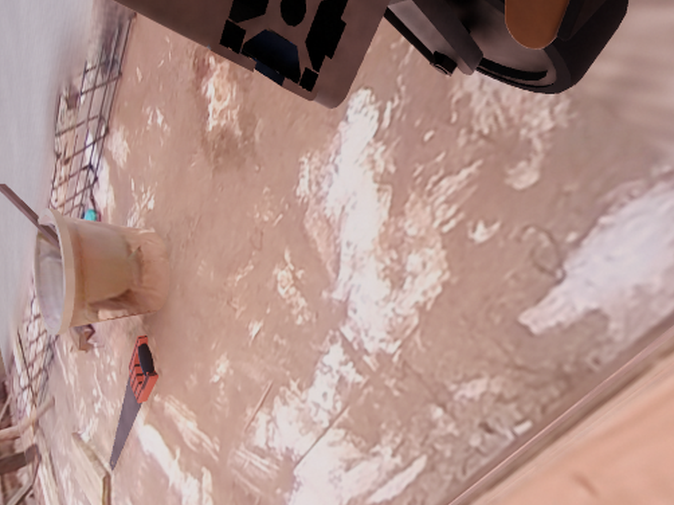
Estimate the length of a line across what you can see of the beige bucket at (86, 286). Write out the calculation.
Actual size ~ 28.8 cm
Opposite edges: (33, 271), (168, 271)
Size in the image = 168 - 33 = 135 px
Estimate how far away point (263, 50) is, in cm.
9.5
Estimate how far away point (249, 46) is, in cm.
10.0
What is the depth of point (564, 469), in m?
0.18
